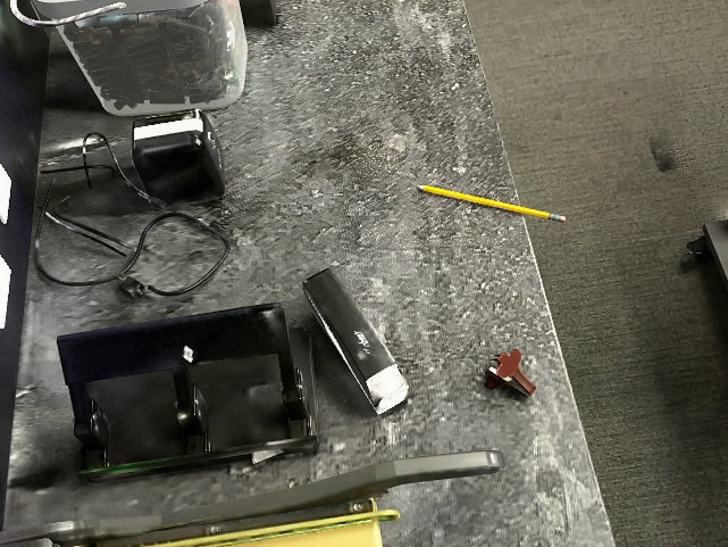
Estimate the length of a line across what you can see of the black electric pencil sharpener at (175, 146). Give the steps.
True size ≈ 11.7 cm
Endpoints: (170, 112), (185, 203)
Apparent size = √((185 − 170)² + (203 − 112)²) = 92 px
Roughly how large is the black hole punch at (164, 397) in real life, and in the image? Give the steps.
True size ≈ 26.0 cm
Endpoints: (72, 411), (314, 375)
Apparent size = √((314 − 72)² + (411 − 375)²) = 245 px
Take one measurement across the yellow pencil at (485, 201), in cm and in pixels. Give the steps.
True size ≈ 18.7 cm
Endpoints: (415, 186), (565, 220)
Apparent size = √((565 − 415)² + (220 − 186)²) = 154 px
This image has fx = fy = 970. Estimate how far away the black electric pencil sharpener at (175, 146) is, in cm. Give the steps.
Depth = focal length × true size / apparent size = 970 × 11.7 / 92 = 123.4 cm
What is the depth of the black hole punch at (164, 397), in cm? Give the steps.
Depth = focal length × true size / apparent size = 970 × 26.0 / 245 = 102.9 cm
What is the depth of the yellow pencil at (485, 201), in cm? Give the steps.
Depth = focal length × true size / apparent size = 970 × 18.7 / 154 = 117.8 cm
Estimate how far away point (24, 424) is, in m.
1.097
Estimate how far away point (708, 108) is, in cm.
233.4
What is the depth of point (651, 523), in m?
1.792
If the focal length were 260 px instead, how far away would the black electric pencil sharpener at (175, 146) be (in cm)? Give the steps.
Depth = focal length × true size / apparent size = 260 × 11.7 / 92 = 33.1 cm
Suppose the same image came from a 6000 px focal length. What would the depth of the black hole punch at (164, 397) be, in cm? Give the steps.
Depth = focal length × true size / apparent size = 6000 × 26.0 / 245 = 636.7 cm
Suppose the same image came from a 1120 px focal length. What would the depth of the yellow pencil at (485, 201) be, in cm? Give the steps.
Depth = focal length × true size / apparent size = 1120 × 18.7 / 154 = 136.0 cm
